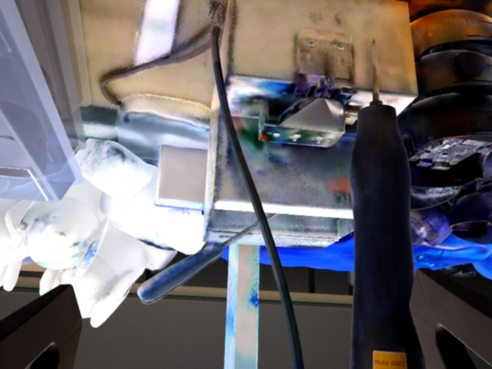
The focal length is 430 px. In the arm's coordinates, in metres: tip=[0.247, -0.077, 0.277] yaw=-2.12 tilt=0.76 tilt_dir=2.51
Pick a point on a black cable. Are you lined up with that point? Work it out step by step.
Black cable: pixel (277, 271)
Spot straight below the gripper: above the image
Error right in the image ≈ 0.014 m
Error up in the image ≈ -0.102 m
Image right, in the arm's axes = (cos(yaw), sin(yaw)) = (cos(-2.12), sin(-2.12)) = (-0.522, -0.853)
Image up, in the arm's axes = (-sin(yaw), cos(yaw)) = (0.853, -0.522)
Move = error right × image right + error up × image up = 0.014 × (-0.522, -0.853) + (-0.102) × (0.853, -0.522) = (-0.094, 0.041) m
Target = tip + move = (0.247, -0.077) + (-0.094, 0.041) = (0.153, -0.036) m
Distance to move = √((-0.094)² + 0.041²) = 0.103 m
Lined up (within 0.02 m)? 0.103 ≥ 0.02, so no
